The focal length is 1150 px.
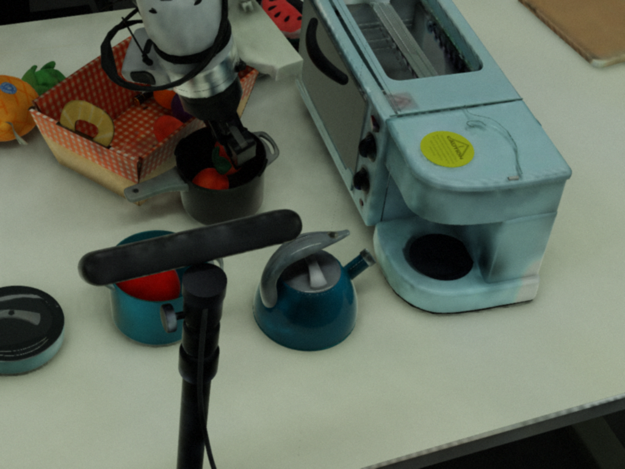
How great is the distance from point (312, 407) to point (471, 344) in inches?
8.63

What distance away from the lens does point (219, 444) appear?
123.8 cm

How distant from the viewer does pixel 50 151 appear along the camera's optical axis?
1555mm

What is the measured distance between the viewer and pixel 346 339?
4.477ft

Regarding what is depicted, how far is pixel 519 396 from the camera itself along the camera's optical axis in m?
1.327

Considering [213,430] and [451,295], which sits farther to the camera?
[451,295]

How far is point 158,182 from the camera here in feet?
4.684

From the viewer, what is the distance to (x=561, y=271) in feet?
4.869

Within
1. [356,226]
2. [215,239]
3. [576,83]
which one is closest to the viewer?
[215,239]

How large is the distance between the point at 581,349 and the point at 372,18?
54.8 centimetres

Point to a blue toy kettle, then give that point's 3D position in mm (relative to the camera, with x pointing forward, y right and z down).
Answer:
[276,312], at (1329, -42, 90)

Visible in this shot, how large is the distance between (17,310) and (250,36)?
40.7cm

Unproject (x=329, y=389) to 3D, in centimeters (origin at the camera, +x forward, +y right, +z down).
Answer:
(130.8, 2.0, 17.6)

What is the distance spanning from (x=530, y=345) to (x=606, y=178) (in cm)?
35.9

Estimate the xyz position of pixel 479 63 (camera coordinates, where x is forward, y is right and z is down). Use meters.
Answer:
(1.449, 0.210, -0.214)

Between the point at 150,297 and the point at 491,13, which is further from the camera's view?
the point at 491,13

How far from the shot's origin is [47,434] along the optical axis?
4.023 ft

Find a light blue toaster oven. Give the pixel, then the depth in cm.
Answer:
(473, 148), 131.4 cm

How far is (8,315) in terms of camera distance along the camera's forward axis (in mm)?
1280
